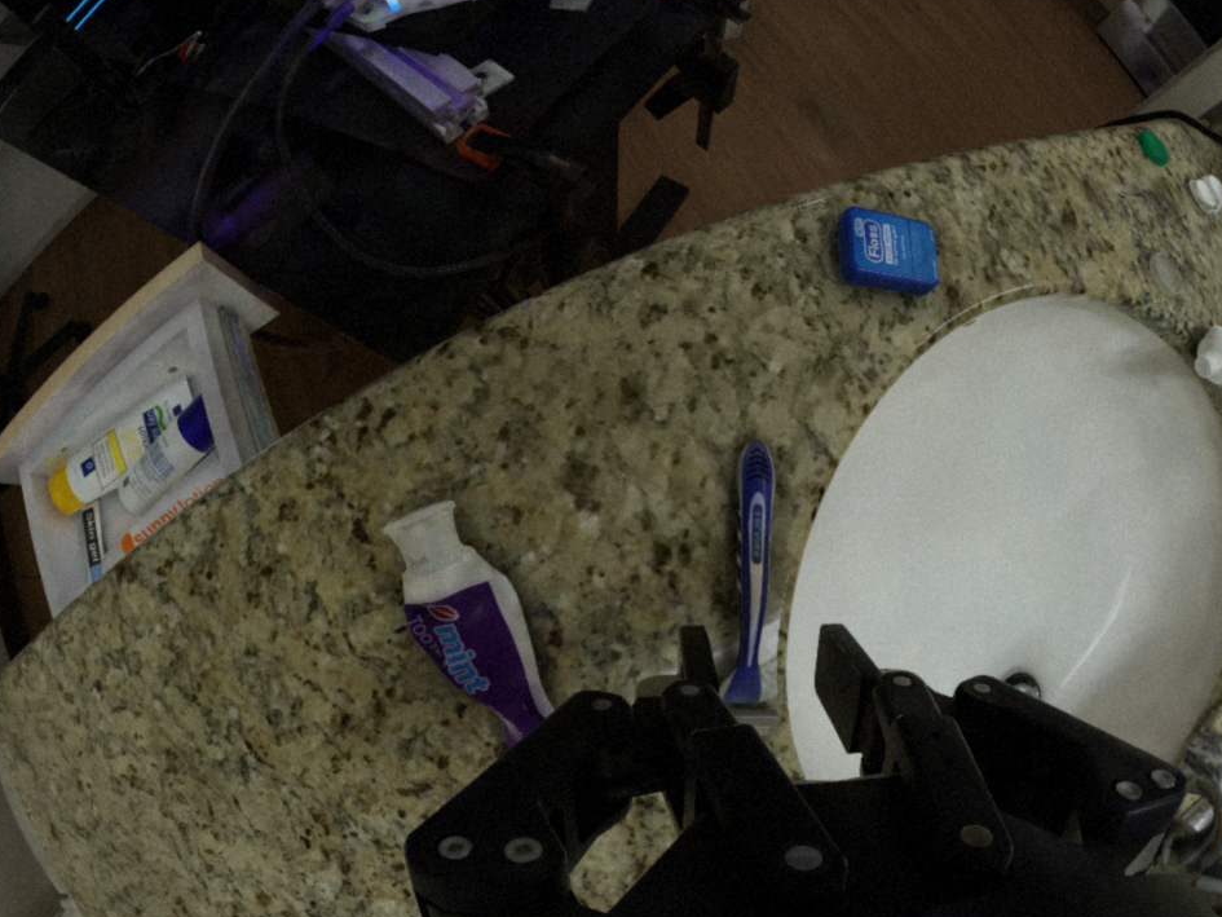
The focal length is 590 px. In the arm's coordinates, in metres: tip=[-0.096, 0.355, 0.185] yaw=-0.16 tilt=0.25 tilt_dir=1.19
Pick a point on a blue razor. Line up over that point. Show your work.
Blue razor: at (758, 538)
Where the gripper would land: (711, 617)
Offset right in the image ≈ 0.017 m
Offset up in the image ≈ 0.034 m
Image right, in the arm's axes = (cos(yaw), sin(yaw)) = (cos(-0.16), sin(-0.16)) = (0.987, -0.159)
Image up, in the arm's axes = (-sin(yaw), cos(yaw)) = (0.159, 0.987)
Move = offset right × image right + offset up × image up = 0.017 × (0.987, -0.159) + 0.034 × (0.159, 0.987) = (0.022, 0.031) m
Target = tip + move = (-0.096, 0.355) + (0.022, 0.031) = (-0.074, 0.386) m
Distance to move = √(0.022² + 0.031²) = 0.038 m
Lined up already (within 0.02 m)? 0.038 ≥ 0.02, so no
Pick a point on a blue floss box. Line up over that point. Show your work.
Blue floss box: at (895, 238)
Where the gripper would land: (711, 617)
Offset right in the image ≈ 0.091 m
Offset up in the image ≈ 0.181 m
Image right, in the arm's axes = (cos(yaw), sin(yaw)) = (cos(-0.16), sin(-0.16)) = (0.987, -0.159)
Image up, in the arm's axes = (-sin(yaw), cos(yaw)) = (0.159, 0.987)
Move = offset right × image right + offset up × image up = 0.091 × (0.987, -0.159) + 0.181 × (0.159, 0.987) = (0.119, 0.164) m
Target = tip + move = (-0.096, 0.355) + (0.119, 0.164) = (0.023, 0.519) m
Distance to move = √(0.119² + 0.164²) = 0.203 m
Lined up already (within 0.02 m)? 0.203 ≥ 0.02, so no
